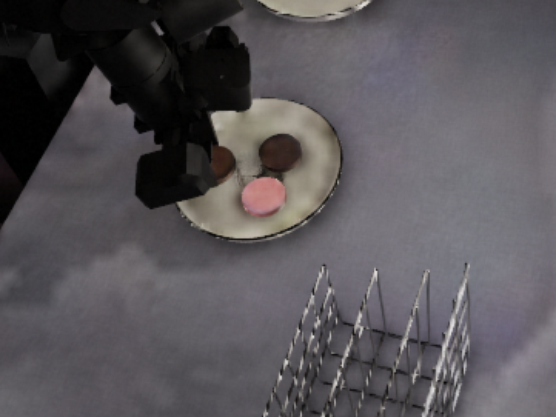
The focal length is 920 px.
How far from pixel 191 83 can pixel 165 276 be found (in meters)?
0.213

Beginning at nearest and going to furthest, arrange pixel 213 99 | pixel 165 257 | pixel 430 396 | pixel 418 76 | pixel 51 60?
pixel 430 396 < pixel 213 99 < pixel 165 257 < pixel 418 76 < pixel 51 60

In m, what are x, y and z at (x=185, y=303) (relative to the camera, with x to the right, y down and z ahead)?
(-0.087, 0.091, 0.886)

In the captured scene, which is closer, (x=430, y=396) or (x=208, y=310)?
(x=430, y=396)

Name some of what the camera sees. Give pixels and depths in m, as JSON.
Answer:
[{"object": "pink round disc", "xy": [267, 202], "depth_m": 0.919}, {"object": "brown round disc", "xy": [279, 148], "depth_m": 0.955}]

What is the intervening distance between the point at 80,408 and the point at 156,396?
0.069 metres

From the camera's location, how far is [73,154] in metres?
1.018

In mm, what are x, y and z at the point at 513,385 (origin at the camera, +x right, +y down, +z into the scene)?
(202, 152, 782)

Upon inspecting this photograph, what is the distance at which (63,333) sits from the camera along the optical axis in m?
0.891

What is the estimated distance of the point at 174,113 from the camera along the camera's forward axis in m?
0.805

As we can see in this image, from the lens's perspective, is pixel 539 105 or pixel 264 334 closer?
pixel 264 334

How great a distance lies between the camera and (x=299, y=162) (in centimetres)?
94.7

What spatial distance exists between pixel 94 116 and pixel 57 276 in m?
0.206

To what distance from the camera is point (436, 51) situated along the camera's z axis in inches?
40.00

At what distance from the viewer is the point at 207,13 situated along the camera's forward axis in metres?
0.739

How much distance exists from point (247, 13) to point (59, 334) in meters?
0.444

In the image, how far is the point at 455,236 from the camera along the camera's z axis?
87.7 cm

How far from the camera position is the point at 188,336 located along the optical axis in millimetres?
865
